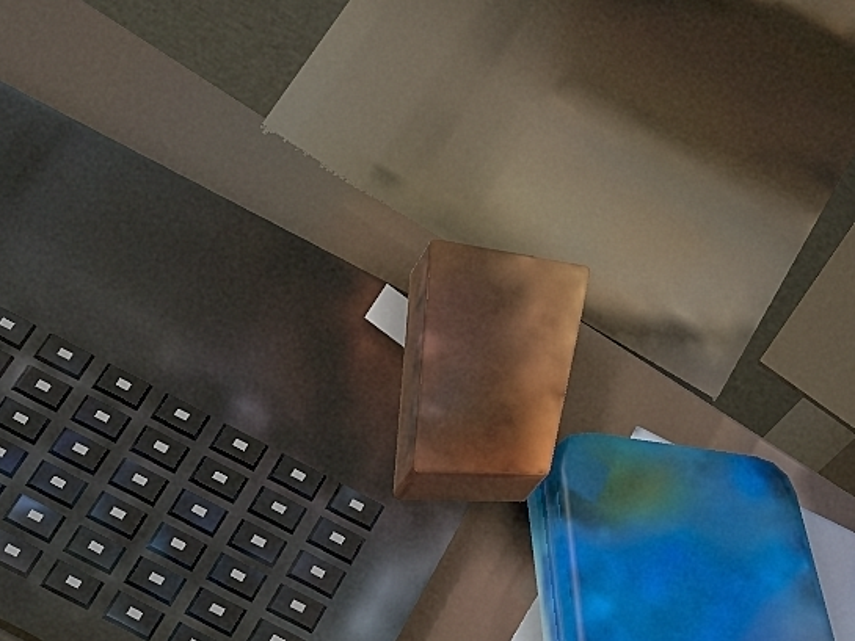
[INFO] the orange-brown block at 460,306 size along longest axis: 3.7 inches.
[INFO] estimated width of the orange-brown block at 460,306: 2.2 inches.
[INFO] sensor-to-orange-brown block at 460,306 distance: 30.5 inches.
